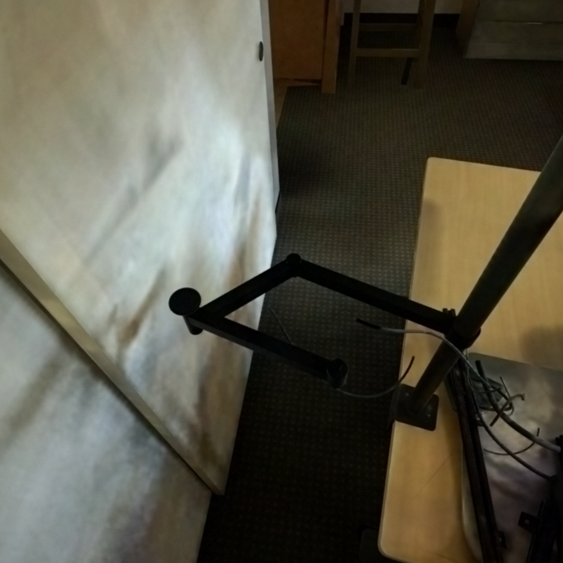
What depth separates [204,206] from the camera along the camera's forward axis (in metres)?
0.931

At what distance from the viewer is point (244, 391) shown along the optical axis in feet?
5.355

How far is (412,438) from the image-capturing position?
2.632 feet

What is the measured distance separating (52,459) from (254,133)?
1.134 m

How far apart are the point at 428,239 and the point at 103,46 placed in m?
0.876

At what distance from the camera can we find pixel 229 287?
1.226 m

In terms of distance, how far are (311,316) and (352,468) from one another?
0.649 m

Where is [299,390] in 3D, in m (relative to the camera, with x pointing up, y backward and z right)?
(-0.434, -1.641, 0.071)

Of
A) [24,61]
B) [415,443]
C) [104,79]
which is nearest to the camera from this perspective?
[24,61]

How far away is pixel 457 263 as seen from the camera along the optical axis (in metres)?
1.050

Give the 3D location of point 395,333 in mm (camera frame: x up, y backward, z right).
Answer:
(-224, -1776, 492)

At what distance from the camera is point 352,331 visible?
179.0cm

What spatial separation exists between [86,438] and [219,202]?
2.062ft

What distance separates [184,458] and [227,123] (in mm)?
856

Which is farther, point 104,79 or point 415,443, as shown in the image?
point 415,443

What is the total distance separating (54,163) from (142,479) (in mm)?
662

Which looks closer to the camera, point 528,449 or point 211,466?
point 528,449

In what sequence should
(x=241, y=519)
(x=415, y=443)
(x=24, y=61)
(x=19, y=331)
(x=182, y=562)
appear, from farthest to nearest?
(x=241, y=519) > (x=182, y=562) > (x=415, y=443) > (x=19, y=331) > (x=24, y=61)

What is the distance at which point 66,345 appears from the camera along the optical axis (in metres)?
0.548

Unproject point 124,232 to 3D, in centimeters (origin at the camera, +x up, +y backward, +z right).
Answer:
(7.0, -58.6, -22.4)

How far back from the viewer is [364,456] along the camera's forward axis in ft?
4.862

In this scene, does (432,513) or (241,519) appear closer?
(432,513)

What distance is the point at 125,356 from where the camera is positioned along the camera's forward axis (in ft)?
2.041
